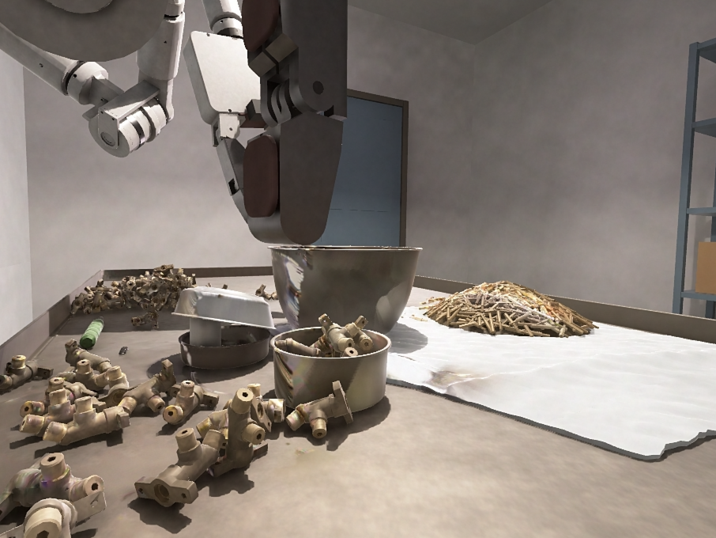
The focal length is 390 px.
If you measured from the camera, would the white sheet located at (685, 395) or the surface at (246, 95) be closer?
In this photo, of the white sheet located at (685, 395) and the surface at (246, 95), the one closer to the camera is the white sheet located at (685, 395).
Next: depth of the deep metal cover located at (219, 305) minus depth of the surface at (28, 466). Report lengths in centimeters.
Depth-wise, the deep metal cover located at (219, 305) exceeds the surface at (28, 466) by 15.0 cm.
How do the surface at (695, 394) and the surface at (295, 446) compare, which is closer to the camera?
Comparing the surface at (695, 394) with the surface at (295, 446), the nearer to the camera is the surface at (295, 446).
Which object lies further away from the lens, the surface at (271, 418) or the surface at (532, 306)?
Of the surface at (271, 418) and the surface at (532, 306), the camera is farther from the surface at (532, 306).
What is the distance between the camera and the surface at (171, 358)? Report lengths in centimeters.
From the viewpoint of this photo, the surface at (171, 358) is 41.1 cm away.
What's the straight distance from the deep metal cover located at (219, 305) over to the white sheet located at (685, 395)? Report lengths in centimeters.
The distance from the deep metal cover located at (219, 305) to the white sheet located at (685, 395) is 40.3 cm.
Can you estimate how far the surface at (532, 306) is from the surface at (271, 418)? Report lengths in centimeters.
The direct distance between the surface at (271, 418) and the surface at (532, 306) works out to 41.1 cm.
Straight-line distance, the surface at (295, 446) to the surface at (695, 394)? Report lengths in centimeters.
The real-world distance between the surface at (295, 446) and the surface at (695, 394) is approximately 32.5 cm.
